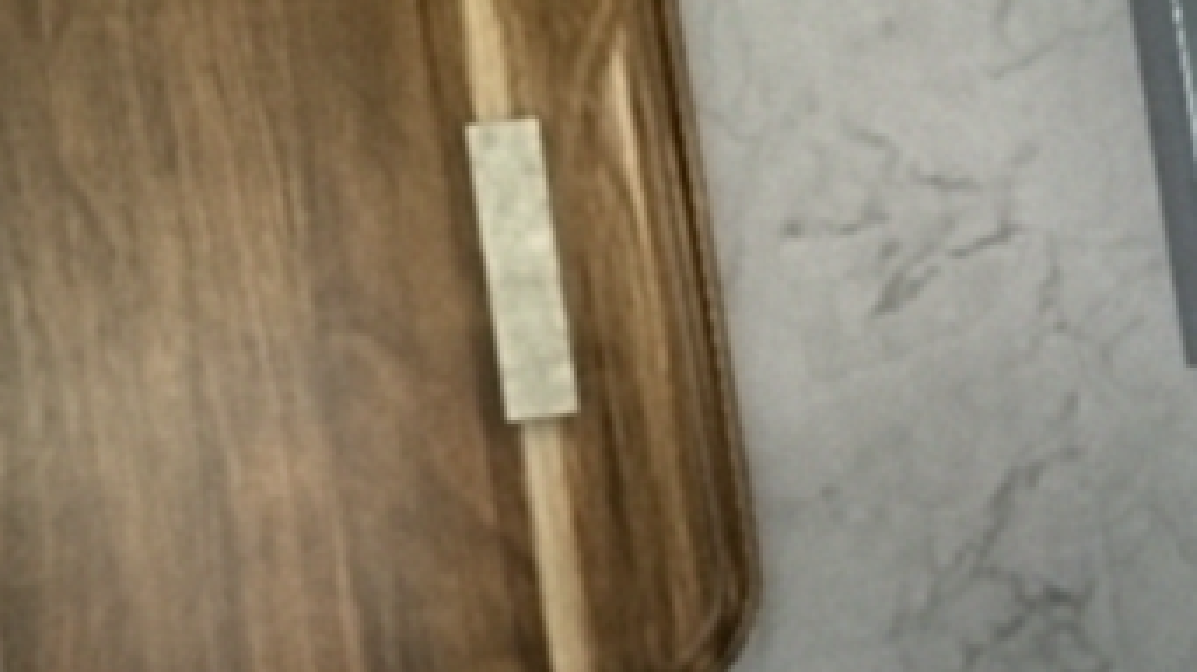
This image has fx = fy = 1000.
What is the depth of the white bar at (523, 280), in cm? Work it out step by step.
Physical size ≈ 12.2 cm
Opposite edges: (501, 123), (542, 415)
Size in the image = √((542 − 501)² + (415 − 123)²) = 295 px
Distance from the camera = focal length × physical size / size in the image = 1000 × 12.2 / 295 = 41.4 cm
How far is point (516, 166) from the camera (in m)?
0.41
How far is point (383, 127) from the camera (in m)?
0.41
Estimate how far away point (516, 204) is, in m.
0.41
